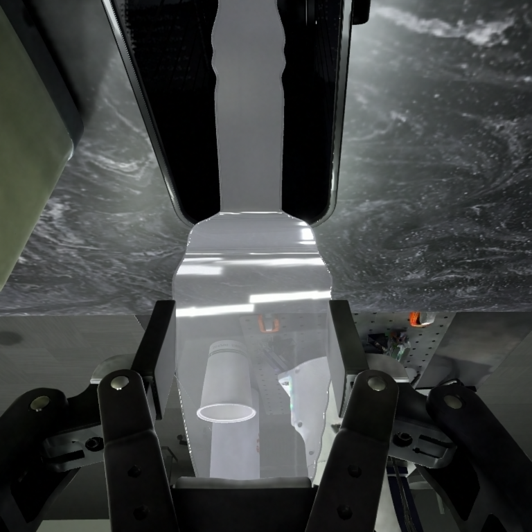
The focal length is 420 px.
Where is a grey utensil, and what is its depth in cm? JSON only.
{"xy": [240, 288], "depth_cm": 15.2}
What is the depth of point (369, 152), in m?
0.28
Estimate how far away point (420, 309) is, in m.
0.44
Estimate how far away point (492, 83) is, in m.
0.24
